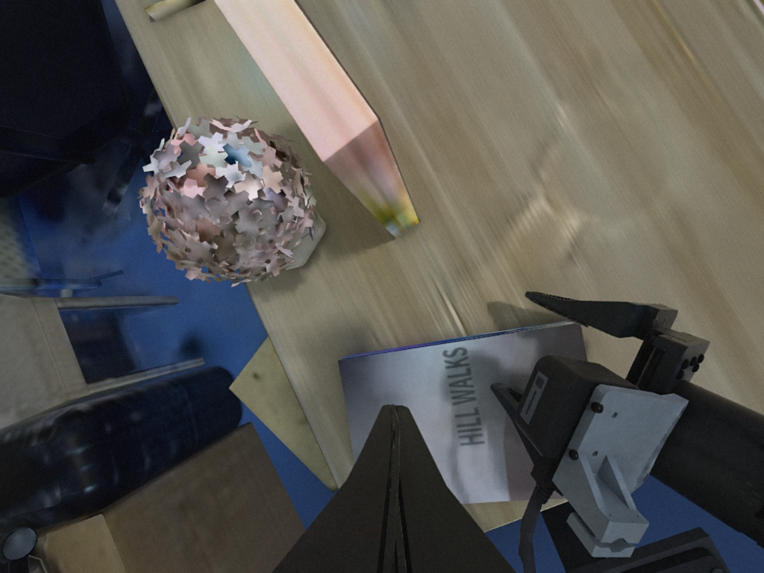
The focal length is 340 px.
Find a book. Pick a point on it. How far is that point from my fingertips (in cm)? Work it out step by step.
Where the fingertips would meet: pixel (391, 426), depth ≈ 9.3 cm
Book: pixel (288, 62), depth ≈ 15.0 cm
Forward = object depth - fingertip depth = 15.0 - 9.3 = 5.7 cm
Right of the fingertips ≈ -4.4 cm
Down from the fingertips ≈ -13.6 cm
Total distance = sqrt(forward^2 + right^2 + down^2) = sqrt(5.7^2 + (-4.4)^2 + (-13.6)^2) = 15.4 cm
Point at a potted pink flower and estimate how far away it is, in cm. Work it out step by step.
Location: (204, 195)
Edges: (148, 226), (305, 171)
Apparent size = sqrt((305 - 148)^2 + (226 - 171)^2) = 166 px
Real size ≈ 11.4 cm
Depth = focal length * real size / apparent size = 340 * 11.4 / 166 = 23.3 cm
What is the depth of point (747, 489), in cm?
15.2
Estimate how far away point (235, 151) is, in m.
0.220
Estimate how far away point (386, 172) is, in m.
0.195
